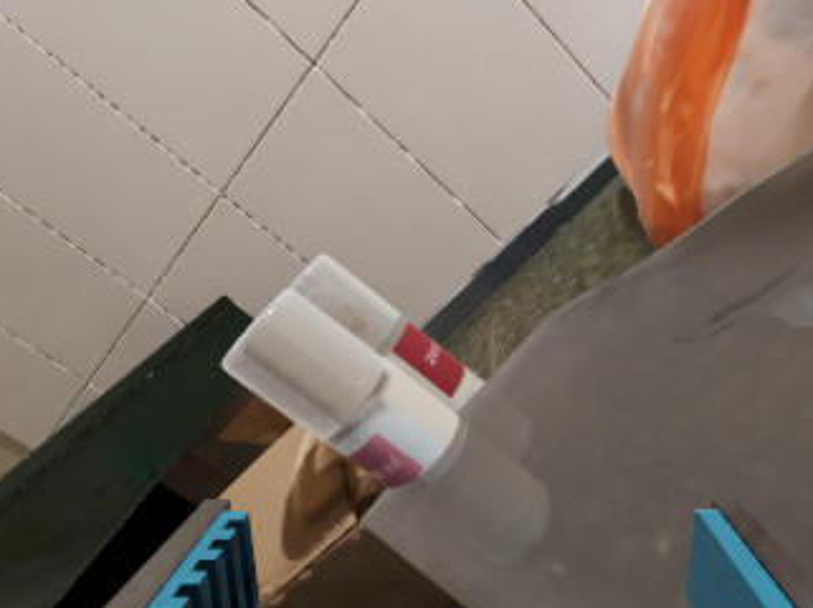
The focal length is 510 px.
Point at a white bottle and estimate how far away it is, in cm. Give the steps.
Location: (421, 424)
Opposite edges: (366, 471), (425, 390)
Apparent size = sqrt((425 - 366)^2 + (471 - 390)^2) = 100 px
Physical size: about 5.0 cm
Distance from the camera = focal length * physical size / apparent size = 510 * 5.0 / 100 = 25.5 cm
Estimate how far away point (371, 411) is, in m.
0.243
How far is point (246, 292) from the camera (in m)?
0.692
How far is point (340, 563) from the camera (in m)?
0.278
